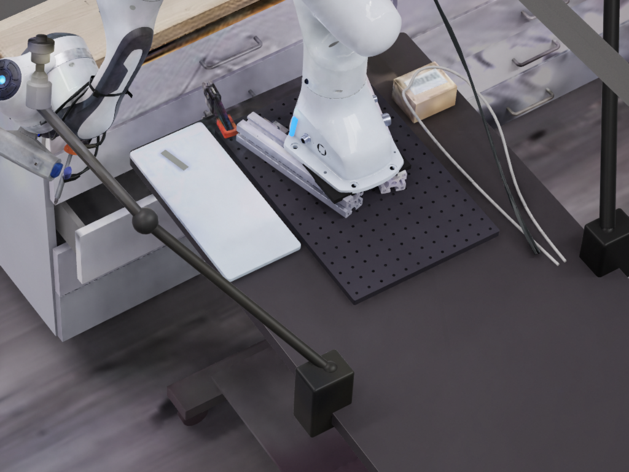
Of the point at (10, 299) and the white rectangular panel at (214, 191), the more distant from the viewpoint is the point at (10, 299).
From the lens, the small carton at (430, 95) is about 4.48 metres away.
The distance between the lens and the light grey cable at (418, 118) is 4.45 metres.
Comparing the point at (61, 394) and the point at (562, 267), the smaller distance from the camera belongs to the point at (562, 267).
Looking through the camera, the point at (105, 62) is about 3.97 metres away.
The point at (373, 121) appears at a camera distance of 4.30 metres.
